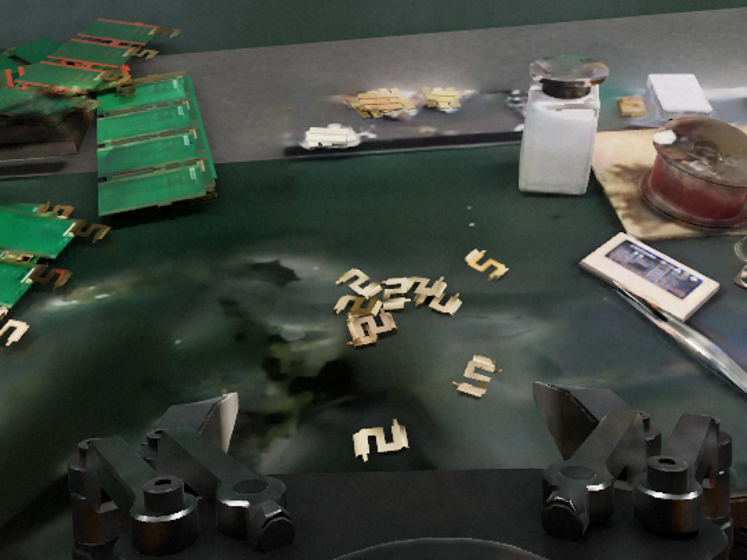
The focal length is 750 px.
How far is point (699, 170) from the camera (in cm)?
51.2
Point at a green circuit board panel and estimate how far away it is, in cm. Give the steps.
Location: (174, 150)
Endpoints: (96, 155), (193, 136)
Size in pixels = √((193 − 96)² + (155 − 136)²) = 99 px
Actual size ≈ 8.0 cm
Distance = focal length × actual size / size in pixels = 750 × 8.0 / 99 = 60.6 cm
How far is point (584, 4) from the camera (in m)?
0.846
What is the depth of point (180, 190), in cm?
57.3
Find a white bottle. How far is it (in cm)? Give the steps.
Location: (567, 155)
Endpoints: (522, 133), (594, 142)
Size in pixels = √((594 − 522)² + (142 − 133)²) = 73 px
Actual size ≈ 5.2 cm
Distance = focal length × actual size / size in pixels = 750 × 5.2 / 73 = 53.4 cm
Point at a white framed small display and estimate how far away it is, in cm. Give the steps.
Location: (630, 259)
Endpoints: (596, 249), (702, 305)
Size in pixels = √((702 − 596)² + (305 − 249)²) = 120 px
Actual size ≈ 7.6 cm
Distance = focal length × actual size / size in pixels = 750 × 7.6 / 120 = 47.5 cm
